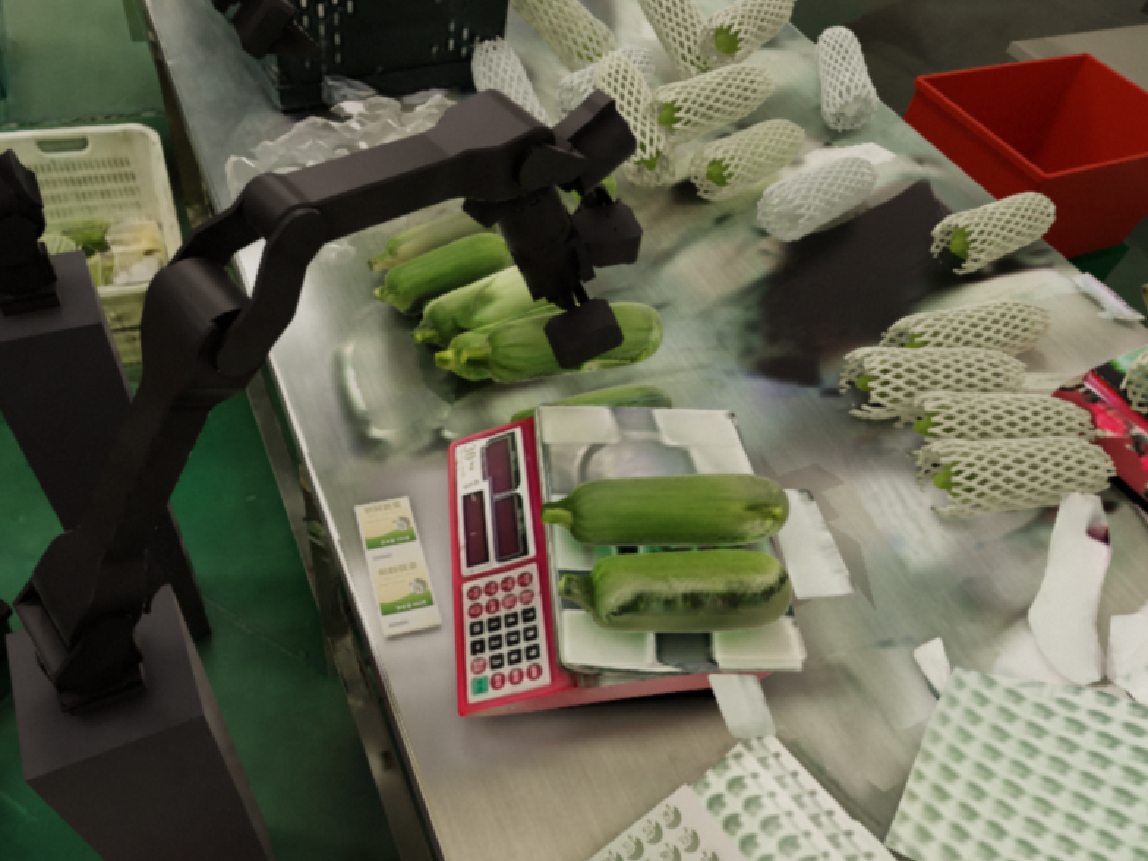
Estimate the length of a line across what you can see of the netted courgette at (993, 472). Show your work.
Real size ≈ 22.6 cm
Edge pixels: (917, 484), (1109, 455)
Apparent size = √((1109 − 917)² + (484 − 455)²) = 194 px
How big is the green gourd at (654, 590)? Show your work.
Real size ≈ 19.5 cm
Edge pixels: (559, 590), (792, 590)
Apparent size = 792 − 559 = 233 px
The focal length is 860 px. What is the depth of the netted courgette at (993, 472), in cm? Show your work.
Depth = focal length × real size / apparent size = 860 × 22.6 / 194 = 100.2 cm
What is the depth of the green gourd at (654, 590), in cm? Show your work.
Depth = focal length × real size / apparent size = 860 × 19.5 / 233 = 72.0 cm
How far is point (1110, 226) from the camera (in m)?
1.95
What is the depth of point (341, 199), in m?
0.55
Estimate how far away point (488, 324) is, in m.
1.05
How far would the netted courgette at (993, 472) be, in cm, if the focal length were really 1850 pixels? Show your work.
Depth = focal length × real size / apparent size = 1850 × 22.6 / 194 = 215.5 cm
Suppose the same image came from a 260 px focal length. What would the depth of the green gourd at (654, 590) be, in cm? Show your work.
Depth = focal length × real size / apparent size = 260 × 19.5 / 233 = 21.8 cm
